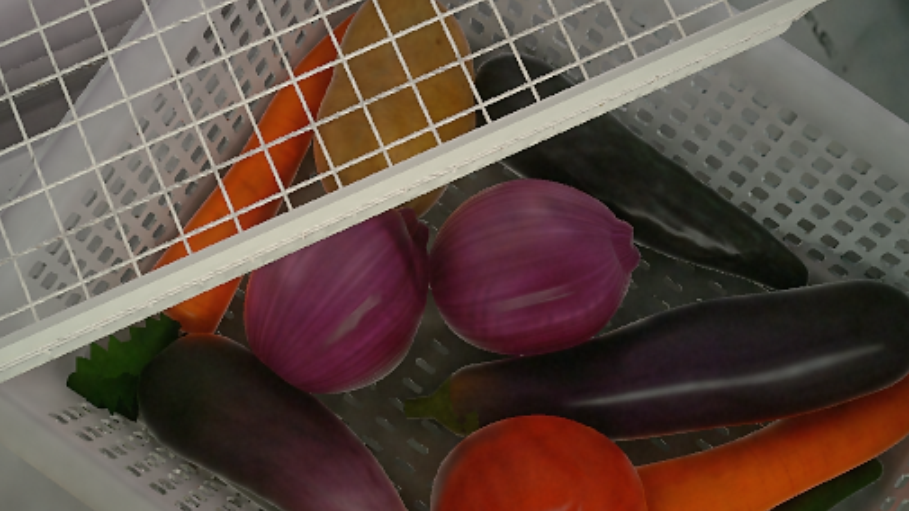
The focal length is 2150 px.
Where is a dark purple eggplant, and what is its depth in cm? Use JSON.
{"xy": [875, 337], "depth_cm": 78.0}
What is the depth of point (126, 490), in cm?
71.1
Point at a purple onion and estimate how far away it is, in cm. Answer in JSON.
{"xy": [548, 256], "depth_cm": 76.7}
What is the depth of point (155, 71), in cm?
73.9
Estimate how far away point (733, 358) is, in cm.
78.1
